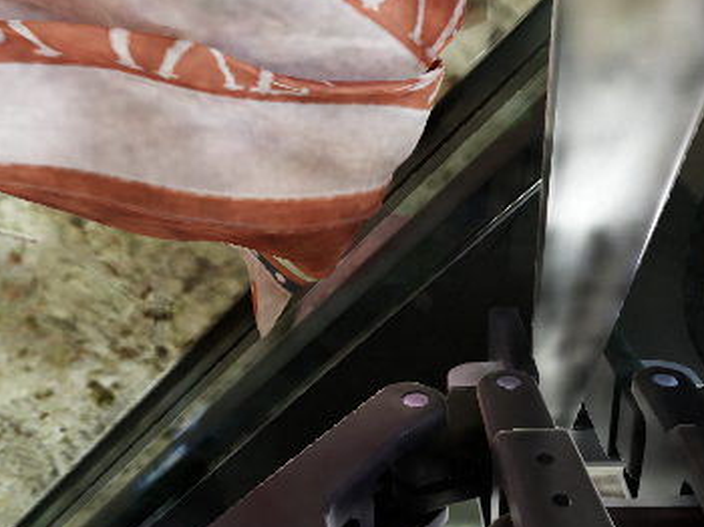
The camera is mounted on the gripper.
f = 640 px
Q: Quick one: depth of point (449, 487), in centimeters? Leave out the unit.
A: 12.0
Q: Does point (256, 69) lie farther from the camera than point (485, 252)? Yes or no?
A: No.
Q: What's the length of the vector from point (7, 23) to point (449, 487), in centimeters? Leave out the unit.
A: 12.3
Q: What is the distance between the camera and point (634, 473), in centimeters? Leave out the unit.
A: 12.2
